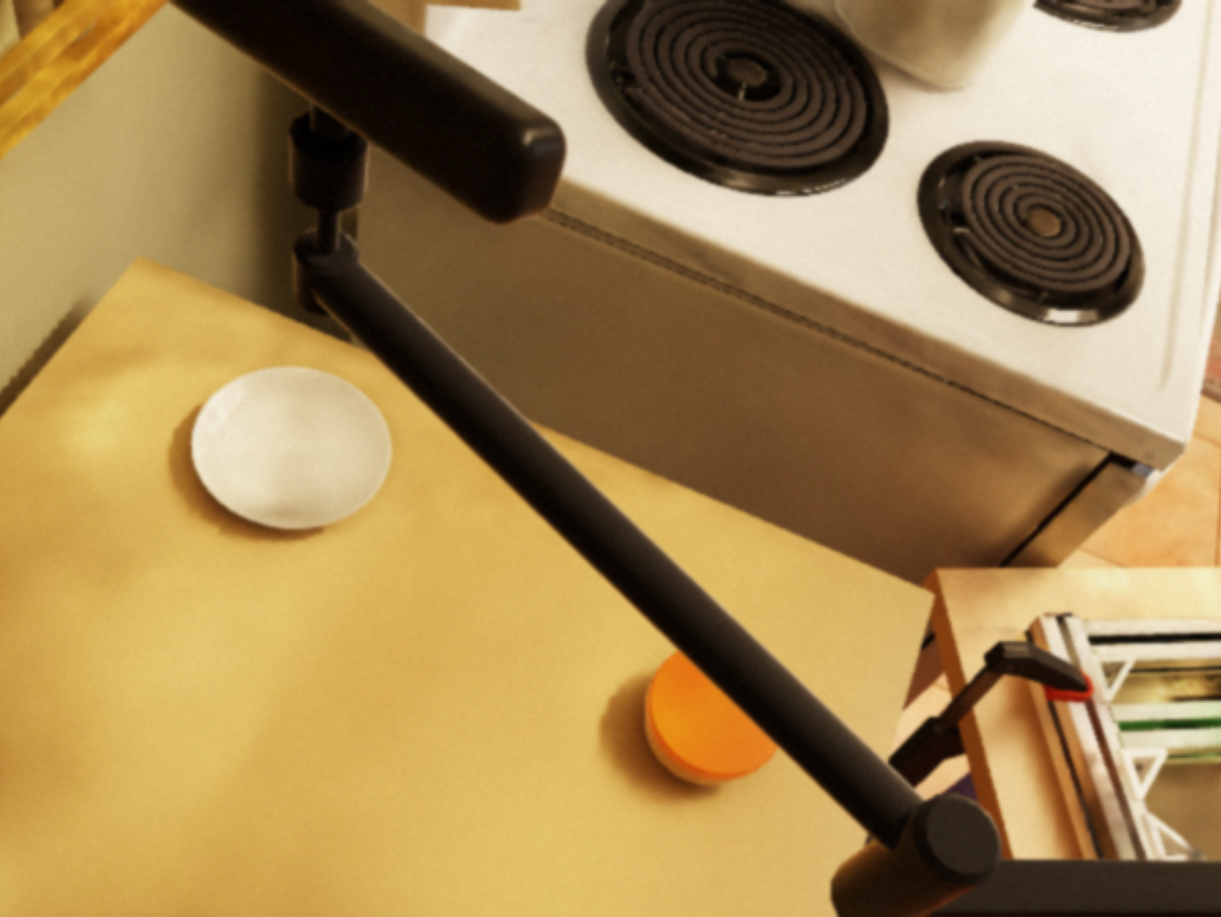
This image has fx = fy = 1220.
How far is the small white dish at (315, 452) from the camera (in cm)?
66.5
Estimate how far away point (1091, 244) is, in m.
0.947
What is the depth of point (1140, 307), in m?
0.943
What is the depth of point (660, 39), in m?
0.946
